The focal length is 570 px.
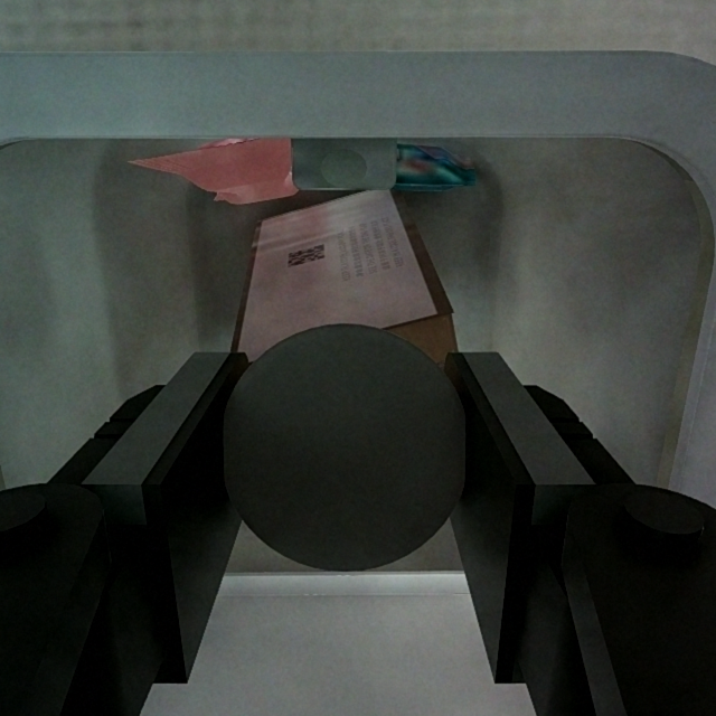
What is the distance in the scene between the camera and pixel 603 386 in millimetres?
144

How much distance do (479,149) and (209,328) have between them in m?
0.136

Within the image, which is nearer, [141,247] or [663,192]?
[663,192]

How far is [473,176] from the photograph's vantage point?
0.224 metres

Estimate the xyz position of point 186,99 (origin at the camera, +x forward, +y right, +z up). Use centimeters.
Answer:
(7.7, -2.3, 3.5)

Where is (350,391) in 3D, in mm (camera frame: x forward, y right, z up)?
(68, -1, -4)

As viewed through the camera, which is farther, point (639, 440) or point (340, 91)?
point (639, 440)

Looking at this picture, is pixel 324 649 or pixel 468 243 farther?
pixel 468 243

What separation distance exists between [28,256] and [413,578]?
0.113 meters

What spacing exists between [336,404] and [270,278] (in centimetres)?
12.3

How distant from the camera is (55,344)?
0.445 feet

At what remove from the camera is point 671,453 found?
0.329 ft

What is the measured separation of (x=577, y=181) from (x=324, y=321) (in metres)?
0.077

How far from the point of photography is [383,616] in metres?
0.131

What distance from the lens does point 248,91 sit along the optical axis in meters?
0.077

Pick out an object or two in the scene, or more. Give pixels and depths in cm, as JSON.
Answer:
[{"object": "dark grey round stopper", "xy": [354, 461], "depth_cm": 6.8}, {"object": "small blue packet", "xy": [460, 169], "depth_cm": 22.4}]

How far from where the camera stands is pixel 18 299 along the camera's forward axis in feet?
0.398

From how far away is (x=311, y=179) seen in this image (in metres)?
0.087
